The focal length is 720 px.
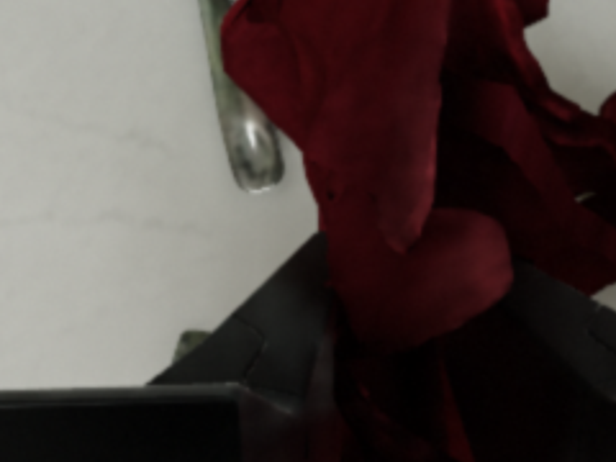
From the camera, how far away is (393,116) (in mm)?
80

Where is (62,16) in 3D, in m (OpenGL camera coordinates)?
(-0.103, 0.090, -0.293)

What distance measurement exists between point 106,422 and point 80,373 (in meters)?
0.224

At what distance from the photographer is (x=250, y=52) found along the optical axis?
0.122 m

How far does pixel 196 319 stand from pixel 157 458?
21.0 cm

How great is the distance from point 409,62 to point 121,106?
8.40 inches

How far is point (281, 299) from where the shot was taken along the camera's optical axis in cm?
8.2

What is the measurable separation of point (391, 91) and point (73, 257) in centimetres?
20.4

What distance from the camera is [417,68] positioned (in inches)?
3.14

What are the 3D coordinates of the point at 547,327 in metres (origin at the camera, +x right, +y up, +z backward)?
(0.024, -0.009, -0.072)

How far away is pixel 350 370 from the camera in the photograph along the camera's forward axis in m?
0.086

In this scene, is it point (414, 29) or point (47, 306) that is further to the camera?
point (47, 306)

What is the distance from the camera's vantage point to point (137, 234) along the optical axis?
259 mm

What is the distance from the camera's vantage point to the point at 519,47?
118 mm

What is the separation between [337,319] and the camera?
0.276ft
